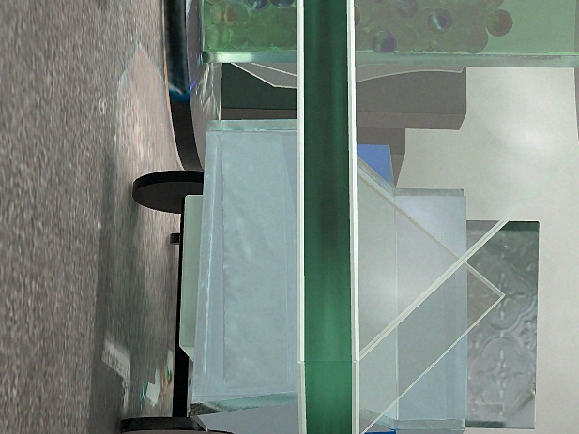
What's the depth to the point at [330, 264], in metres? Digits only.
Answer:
0.103
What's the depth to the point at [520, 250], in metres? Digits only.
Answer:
0.561
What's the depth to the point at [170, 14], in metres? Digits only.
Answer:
0.567
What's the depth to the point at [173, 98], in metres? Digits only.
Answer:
0.586
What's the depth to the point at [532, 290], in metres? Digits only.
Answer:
0.558
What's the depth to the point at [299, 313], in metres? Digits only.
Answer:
0.102
